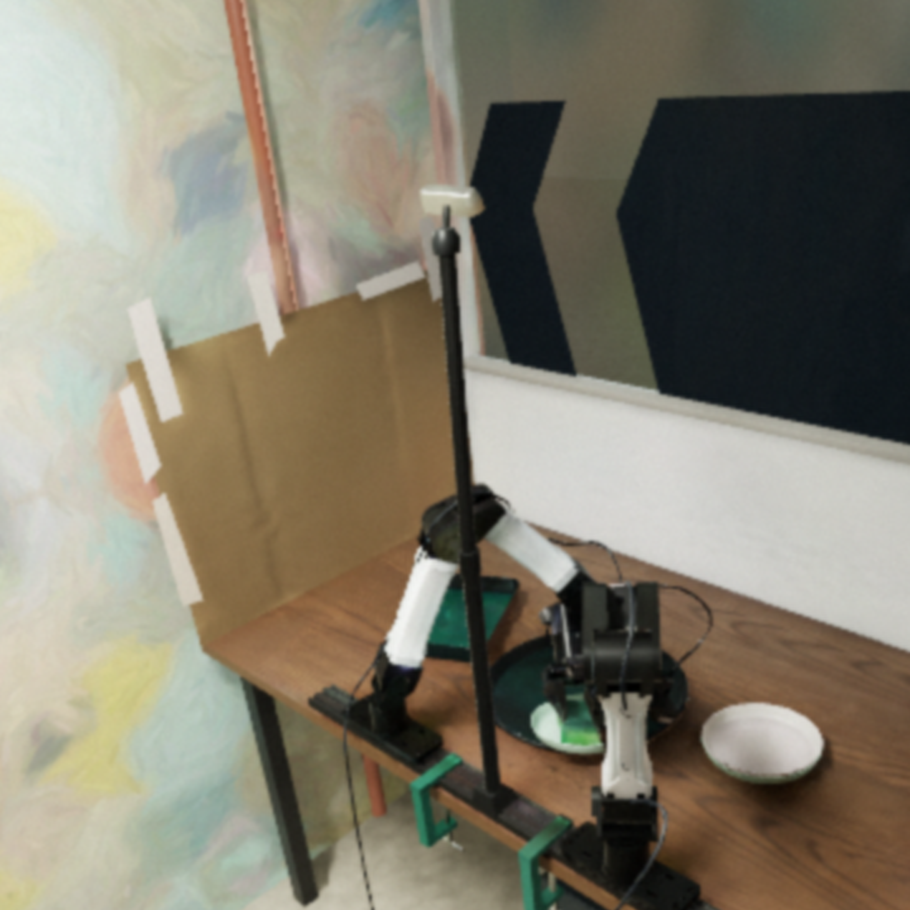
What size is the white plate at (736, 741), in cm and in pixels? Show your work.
Real size: about 18.3 cm
Opposite edges: (703, 740), (820, 740)
Apparent size = 820 - 703 = 117 px
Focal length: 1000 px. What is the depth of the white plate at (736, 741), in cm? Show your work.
Depth = focal length * real size / apparent size = 1000 * 18.3 / 117 = 156.4 cm
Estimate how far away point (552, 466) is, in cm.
229.2
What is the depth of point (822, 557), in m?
1.87
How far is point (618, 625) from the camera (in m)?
1.23
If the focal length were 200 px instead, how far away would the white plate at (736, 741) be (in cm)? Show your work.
Depth = focal length * real size / apparent size = 200 * 18.3 / 117 = 31.3 cm
